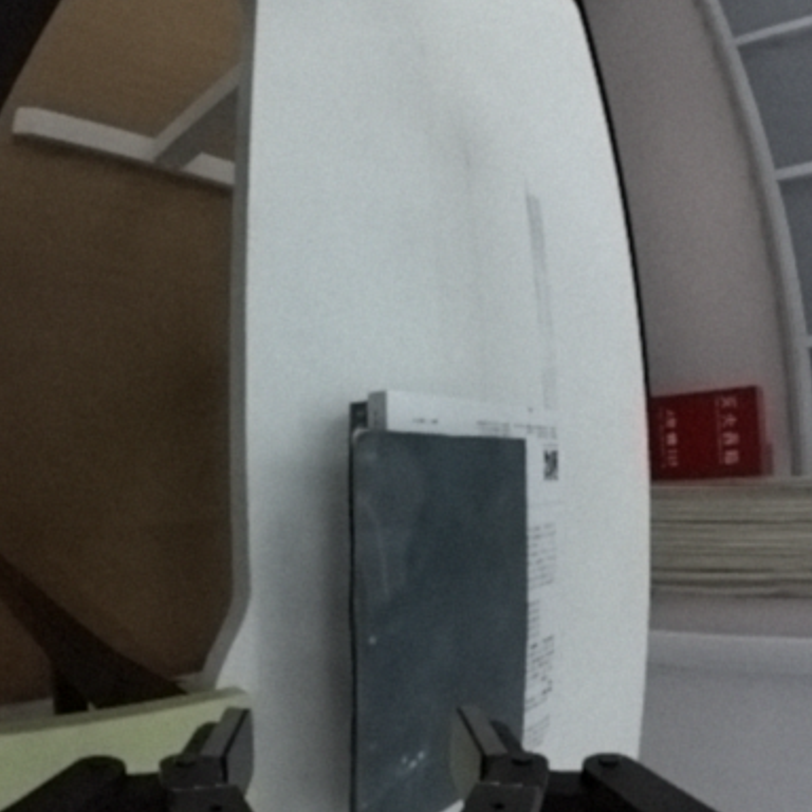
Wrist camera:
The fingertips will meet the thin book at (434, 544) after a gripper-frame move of 4.3 centimeters to the right, 4.3 centimeters up and 14.4 centimeters forward.
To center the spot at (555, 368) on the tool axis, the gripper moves 18.6 centimeters to the right and 17.3 centimeters up.
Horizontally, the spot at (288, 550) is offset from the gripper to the left.
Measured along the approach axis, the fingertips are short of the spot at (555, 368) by 36.0 centimeters.
